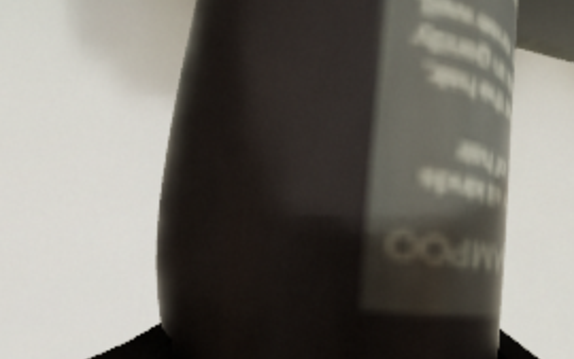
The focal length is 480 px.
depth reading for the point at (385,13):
7.7 cm
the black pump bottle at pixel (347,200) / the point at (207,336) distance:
3.1 cm
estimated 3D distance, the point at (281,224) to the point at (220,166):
1.5 cm
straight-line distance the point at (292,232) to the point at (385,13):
3.6 cm
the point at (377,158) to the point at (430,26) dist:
2.2 cm
